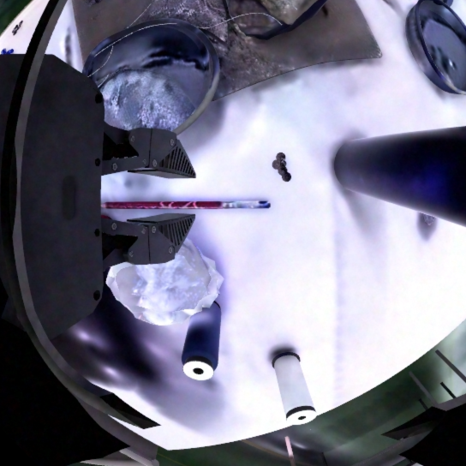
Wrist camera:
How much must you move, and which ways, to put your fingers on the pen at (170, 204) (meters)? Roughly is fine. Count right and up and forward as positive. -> (-0.03, -0.01, 0.04)
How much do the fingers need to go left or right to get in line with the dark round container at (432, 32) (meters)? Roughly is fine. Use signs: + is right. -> 0.32
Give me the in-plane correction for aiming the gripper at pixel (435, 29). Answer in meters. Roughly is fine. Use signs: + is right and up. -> (0.33, 0.26)
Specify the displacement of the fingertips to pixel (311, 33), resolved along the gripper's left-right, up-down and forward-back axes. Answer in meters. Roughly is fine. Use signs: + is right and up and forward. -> (0.12, 0.19, 0.04)
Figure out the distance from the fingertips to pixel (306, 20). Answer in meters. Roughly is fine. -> 0.24
